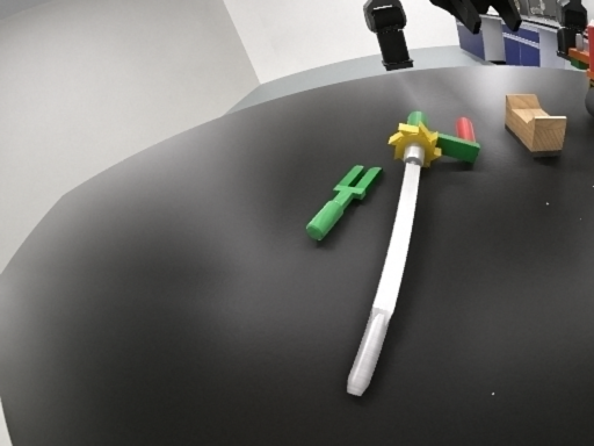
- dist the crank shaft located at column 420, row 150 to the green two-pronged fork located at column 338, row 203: 7.1 cm
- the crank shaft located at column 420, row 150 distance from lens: 16.6 cm
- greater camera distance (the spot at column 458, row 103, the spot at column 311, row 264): the spot at column 458, row 103
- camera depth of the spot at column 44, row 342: 19.6 cm
